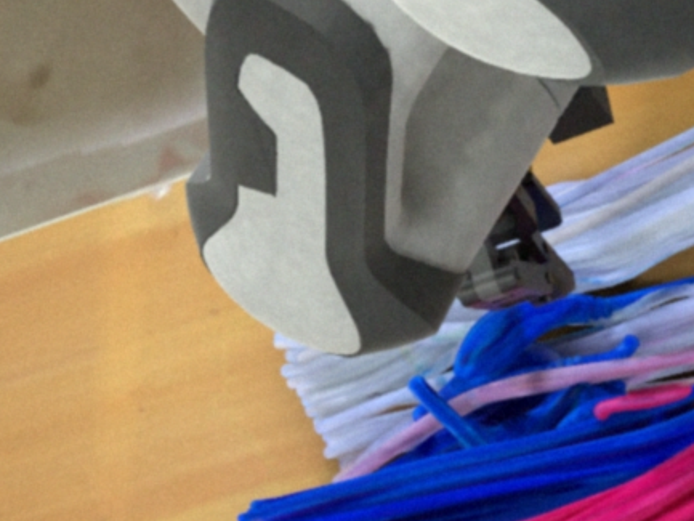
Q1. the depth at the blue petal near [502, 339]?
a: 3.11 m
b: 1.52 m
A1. b

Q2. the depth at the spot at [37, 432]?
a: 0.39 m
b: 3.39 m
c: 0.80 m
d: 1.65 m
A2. d

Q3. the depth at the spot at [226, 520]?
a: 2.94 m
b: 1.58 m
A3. b

